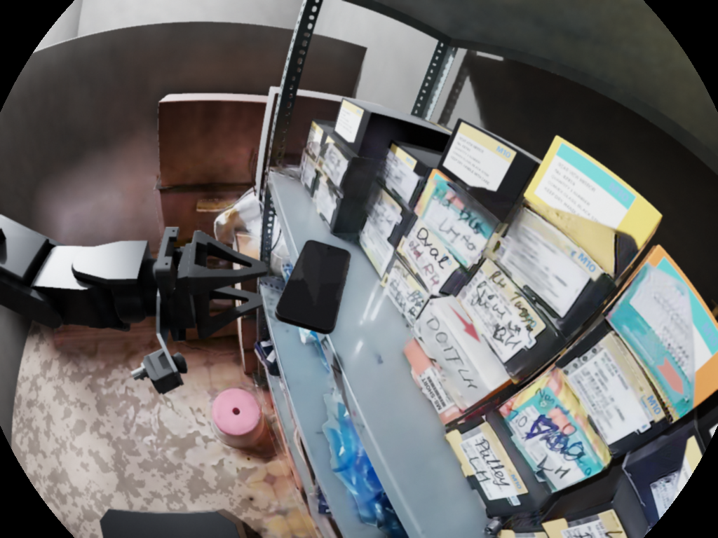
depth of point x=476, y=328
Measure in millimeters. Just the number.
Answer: 248
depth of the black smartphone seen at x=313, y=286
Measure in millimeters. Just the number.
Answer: 340
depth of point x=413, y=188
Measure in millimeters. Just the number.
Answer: 325
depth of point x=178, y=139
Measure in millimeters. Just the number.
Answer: 737
